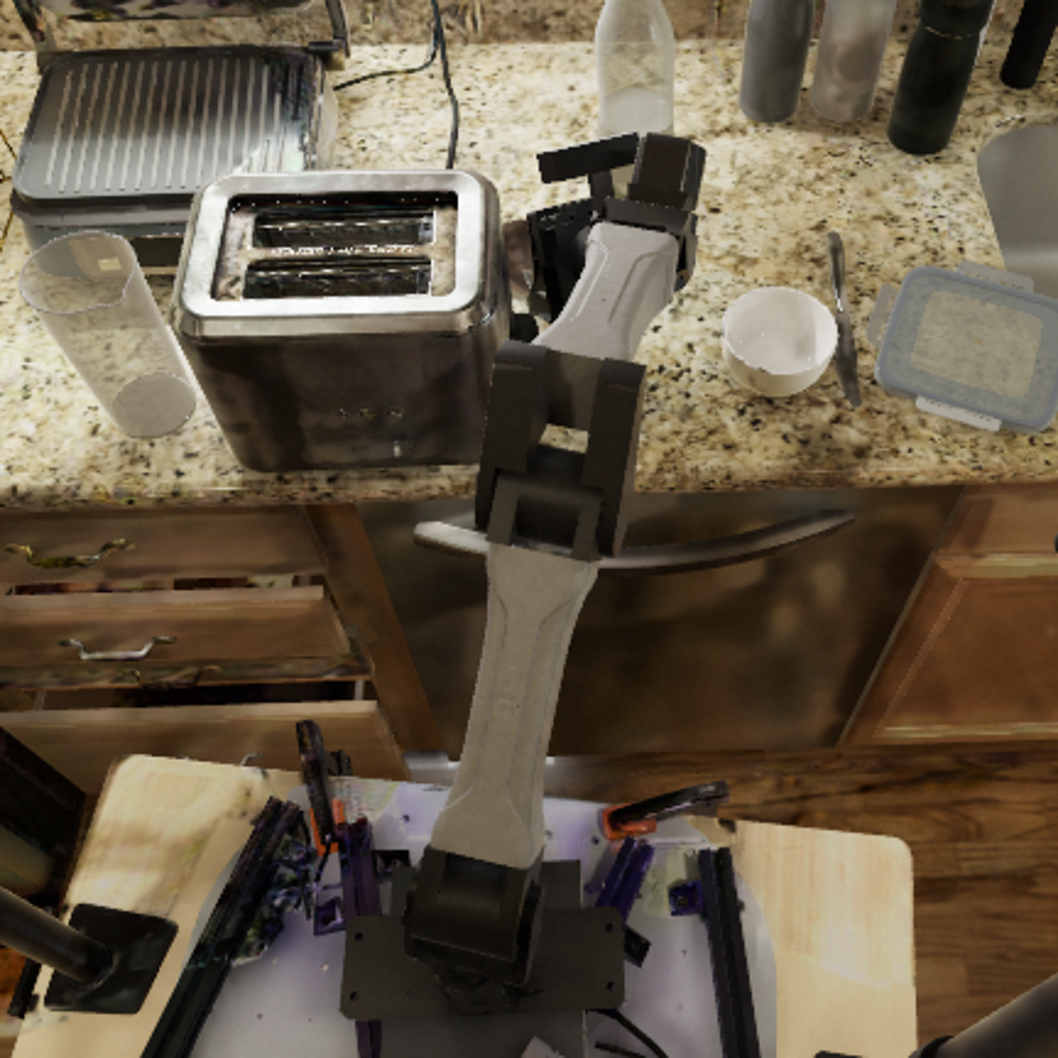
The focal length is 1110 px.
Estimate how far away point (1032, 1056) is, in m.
0.458
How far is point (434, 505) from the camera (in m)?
1.078
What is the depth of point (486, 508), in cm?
68.8
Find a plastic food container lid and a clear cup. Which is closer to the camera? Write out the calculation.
Plastic food container lid: pixel (953, 314), depth ≈ 110.3 cm
Clear cup: pixel (77, 280), depth ≈ 94.9 cm
Comparison: 94.9 < 110.3
Answer: clear cup
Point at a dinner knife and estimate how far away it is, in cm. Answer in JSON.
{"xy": [833, 243], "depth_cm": 115.5}
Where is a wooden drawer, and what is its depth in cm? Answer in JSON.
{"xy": [94, 623], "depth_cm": 118.5}
